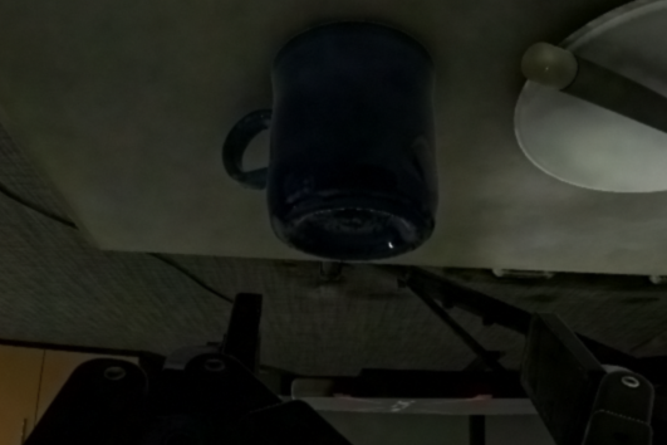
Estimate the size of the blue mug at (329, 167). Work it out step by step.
Real size ≈ 8.3 cm
Edges: (325, 22), (333, 260)
Size in the image = √((333 − 325)² + (260 − 22)²) = 238 px
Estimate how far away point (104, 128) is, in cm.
27.3
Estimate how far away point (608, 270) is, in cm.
41.3
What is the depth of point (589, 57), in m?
0.196
